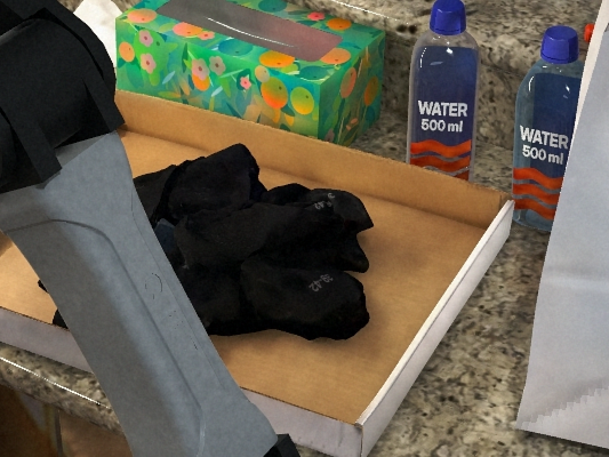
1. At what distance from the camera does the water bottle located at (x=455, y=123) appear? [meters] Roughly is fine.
1.5 m.
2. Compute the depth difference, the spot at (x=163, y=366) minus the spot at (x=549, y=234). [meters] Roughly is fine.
-0.6 m.
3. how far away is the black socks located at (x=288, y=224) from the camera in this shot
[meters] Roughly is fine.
1.4 m.
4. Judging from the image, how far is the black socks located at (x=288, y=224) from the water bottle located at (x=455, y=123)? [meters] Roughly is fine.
0.2 m.
